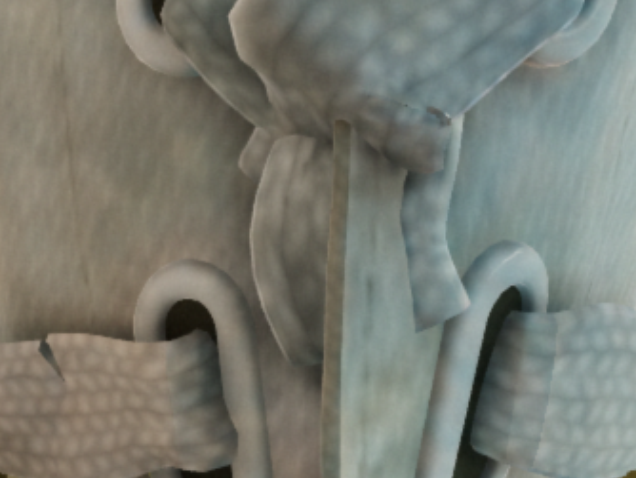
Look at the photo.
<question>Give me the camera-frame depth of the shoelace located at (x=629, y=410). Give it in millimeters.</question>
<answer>41 millimetres</answer>
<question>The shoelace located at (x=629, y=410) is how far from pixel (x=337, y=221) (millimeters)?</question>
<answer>27 millimetres</answer>
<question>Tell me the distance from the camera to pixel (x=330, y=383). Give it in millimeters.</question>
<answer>32 millimetres</answer>
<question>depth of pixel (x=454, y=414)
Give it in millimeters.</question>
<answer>36 millimetres</answer>
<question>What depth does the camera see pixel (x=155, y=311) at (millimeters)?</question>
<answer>42 millimetres</answer>
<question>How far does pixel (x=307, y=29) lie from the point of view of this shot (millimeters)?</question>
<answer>26 millimetres</answer>
